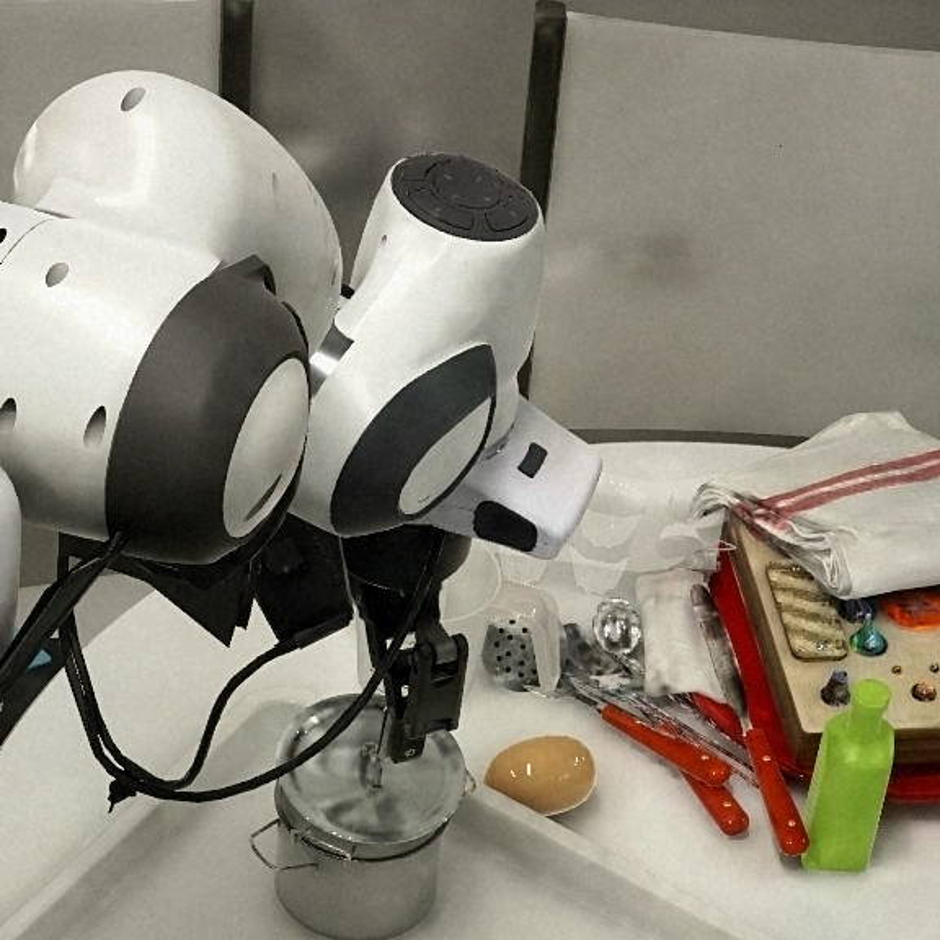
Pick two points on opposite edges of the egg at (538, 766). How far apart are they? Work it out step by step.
Real size ~ 5.3 cm
Opposite edges: (506, 749), (590, 794)
Apparent size = sqrt((590 - 506)**2 + (794 - 749)**2) = 95 px
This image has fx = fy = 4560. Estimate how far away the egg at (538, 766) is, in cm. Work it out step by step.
Depth = focal length * real size / apparent size = 4560 * 5.3 / 95 = 254.4 cm
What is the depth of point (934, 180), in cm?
310.5
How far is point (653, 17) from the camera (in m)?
3.18
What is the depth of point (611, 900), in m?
2.48
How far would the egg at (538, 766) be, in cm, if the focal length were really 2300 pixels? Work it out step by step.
Depth = focal length * real size / apparent size = 2300 * 5.3 / 95 = 128.3 cm
